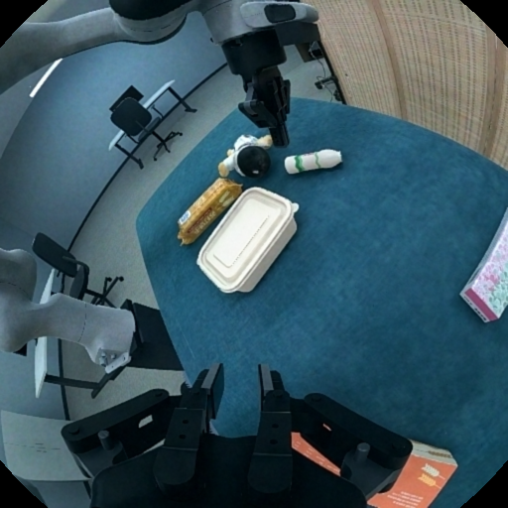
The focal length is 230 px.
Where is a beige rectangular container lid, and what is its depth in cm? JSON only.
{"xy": [242, 232], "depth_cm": 37.8}
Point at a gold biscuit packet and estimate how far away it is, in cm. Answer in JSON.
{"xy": [199, 210], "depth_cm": 49.1}
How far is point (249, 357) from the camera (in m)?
0.344
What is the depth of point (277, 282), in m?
0.376
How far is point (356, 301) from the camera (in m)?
0.295
